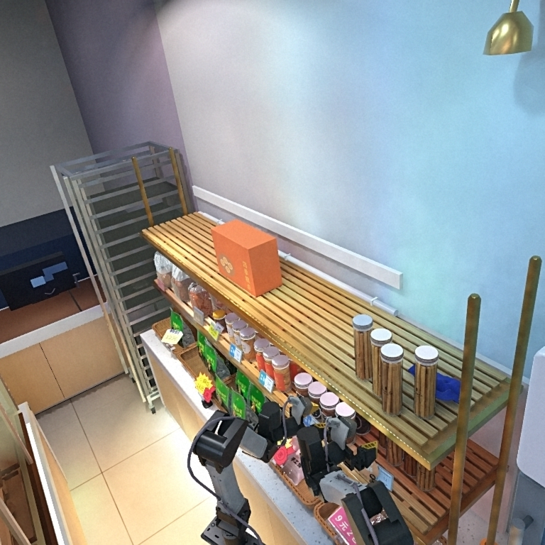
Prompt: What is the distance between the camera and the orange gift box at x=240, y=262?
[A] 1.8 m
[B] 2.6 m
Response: A

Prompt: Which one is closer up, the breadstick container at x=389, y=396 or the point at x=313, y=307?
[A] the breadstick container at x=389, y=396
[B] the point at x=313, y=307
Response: A

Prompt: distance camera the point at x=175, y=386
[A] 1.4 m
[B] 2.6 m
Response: B

